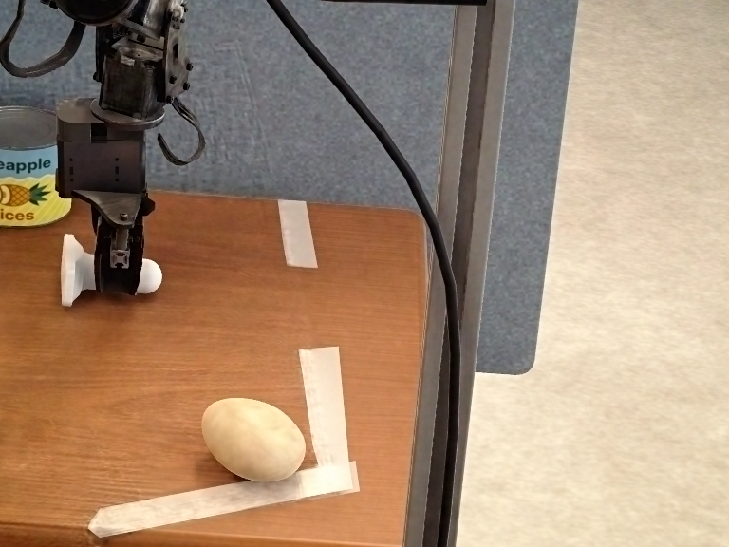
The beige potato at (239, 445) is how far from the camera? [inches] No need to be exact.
about 43 inches
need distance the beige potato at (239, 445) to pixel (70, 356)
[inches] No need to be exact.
about 6 inches
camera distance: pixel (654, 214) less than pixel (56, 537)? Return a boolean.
false
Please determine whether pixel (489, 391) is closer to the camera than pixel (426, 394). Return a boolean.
false
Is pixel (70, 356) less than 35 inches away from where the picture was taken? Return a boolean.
false
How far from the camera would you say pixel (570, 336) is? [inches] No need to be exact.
about 108 inches
